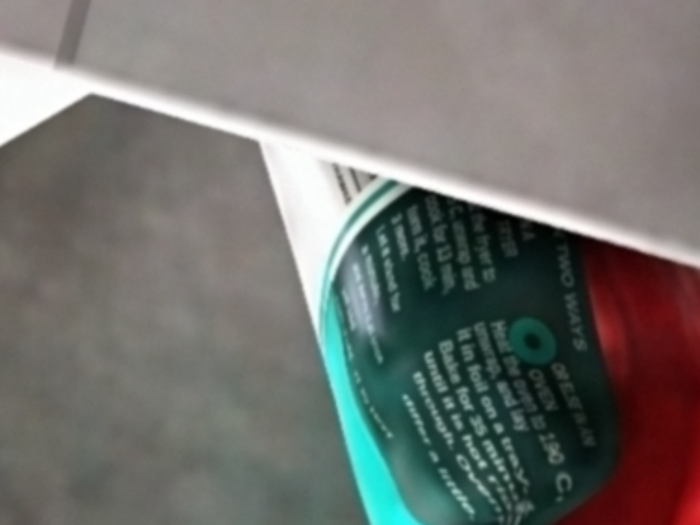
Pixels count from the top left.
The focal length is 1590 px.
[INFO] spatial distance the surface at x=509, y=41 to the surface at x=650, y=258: 38 mm
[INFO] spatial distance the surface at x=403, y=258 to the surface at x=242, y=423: 107 mm
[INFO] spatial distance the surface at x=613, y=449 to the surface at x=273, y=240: 128 mm
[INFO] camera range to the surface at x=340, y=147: 180 mm
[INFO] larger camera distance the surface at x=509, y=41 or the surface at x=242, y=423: the surface at x=242, y=423
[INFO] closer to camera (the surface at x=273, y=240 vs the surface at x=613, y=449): the surface at x=613, y=449
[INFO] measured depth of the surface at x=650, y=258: 204 mm
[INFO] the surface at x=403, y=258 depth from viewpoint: 202 mm
